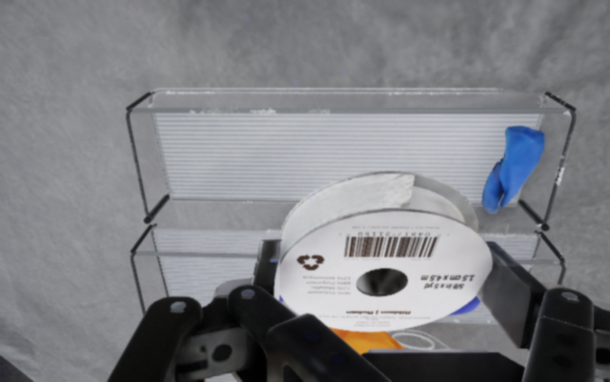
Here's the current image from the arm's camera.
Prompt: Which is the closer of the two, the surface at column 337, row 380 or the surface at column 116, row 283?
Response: The surface at column 337, row 380

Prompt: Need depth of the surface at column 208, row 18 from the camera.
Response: 0.232 m

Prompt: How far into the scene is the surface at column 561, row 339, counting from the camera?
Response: 0.089 m

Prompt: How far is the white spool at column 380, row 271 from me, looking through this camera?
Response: 0.168 m

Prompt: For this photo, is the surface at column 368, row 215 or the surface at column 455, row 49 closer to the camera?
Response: The surface at column 368, row 215

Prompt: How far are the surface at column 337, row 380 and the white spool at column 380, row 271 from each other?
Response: 0.095 m

